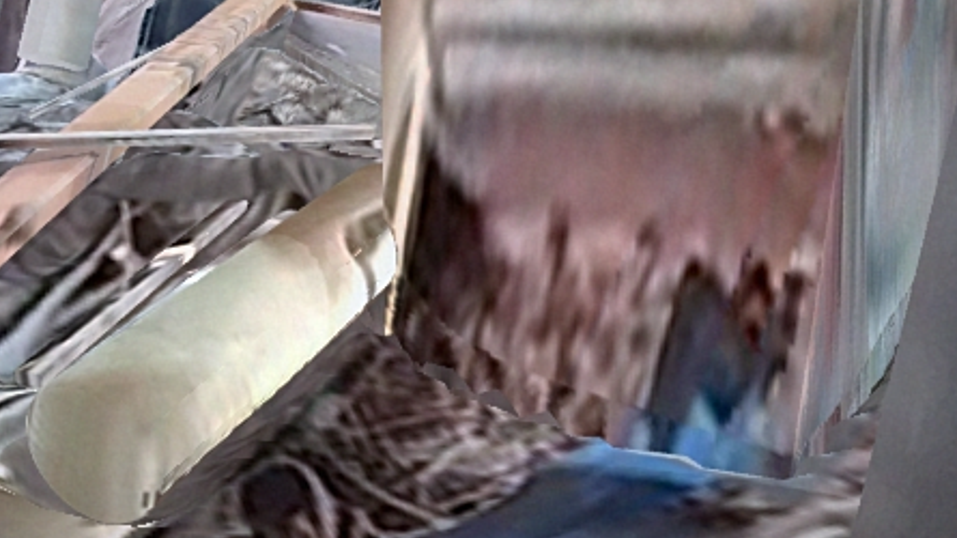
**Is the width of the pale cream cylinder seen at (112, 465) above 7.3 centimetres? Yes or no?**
No

